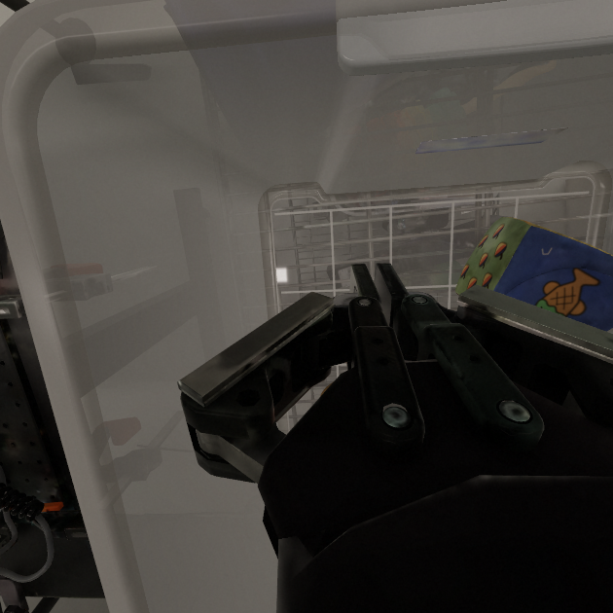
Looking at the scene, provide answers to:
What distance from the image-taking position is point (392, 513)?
0.151ft

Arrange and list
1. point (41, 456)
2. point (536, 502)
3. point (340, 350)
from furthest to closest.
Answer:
point (41, 456), point (340, 350), point (536, 502)

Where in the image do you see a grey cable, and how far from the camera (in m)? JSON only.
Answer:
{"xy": [26, 579], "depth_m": 0.371}

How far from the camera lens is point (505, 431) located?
7.1cm

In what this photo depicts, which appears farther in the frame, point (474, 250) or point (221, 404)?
point (474, 250)

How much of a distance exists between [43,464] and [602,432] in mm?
524

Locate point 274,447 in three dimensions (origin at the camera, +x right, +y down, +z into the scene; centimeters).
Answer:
(-0.8, 3.4, 8.2)

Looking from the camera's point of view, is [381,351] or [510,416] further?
[381,351]

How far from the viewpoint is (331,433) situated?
0.077m

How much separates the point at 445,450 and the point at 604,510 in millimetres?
37

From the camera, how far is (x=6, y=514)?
409 mm

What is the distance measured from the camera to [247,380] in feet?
0.292

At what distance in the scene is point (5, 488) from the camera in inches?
14.74

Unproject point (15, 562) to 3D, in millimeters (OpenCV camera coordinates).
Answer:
(-397, 350, 464)

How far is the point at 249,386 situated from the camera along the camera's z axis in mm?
87

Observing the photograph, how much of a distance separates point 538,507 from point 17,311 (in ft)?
1.309

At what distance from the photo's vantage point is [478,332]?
0.118 m
